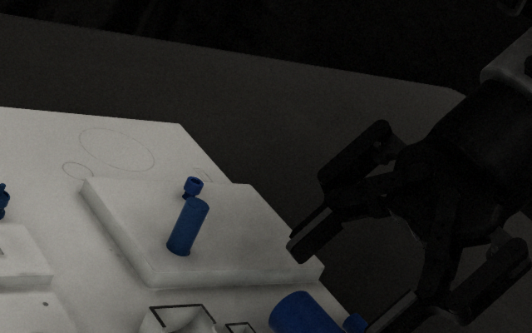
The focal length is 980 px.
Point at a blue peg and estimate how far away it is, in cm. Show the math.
Position in the image: (192, 206)
Endpoints: (175, 253), (200, 199)
Span in the image = √((200 - 175)² + (253 - 199)²) = 60 px
Actual span ≈ 3.9 cm
Depth = focal length · actual span / span in the image = 980 · 3.9 / 60 = 63.7 cm
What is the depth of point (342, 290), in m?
0.729
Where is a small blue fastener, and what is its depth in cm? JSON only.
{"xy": [194, 185], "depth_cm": 69.8}
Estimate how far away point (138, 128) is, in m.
0.808
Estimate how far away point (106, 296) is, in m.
0.587
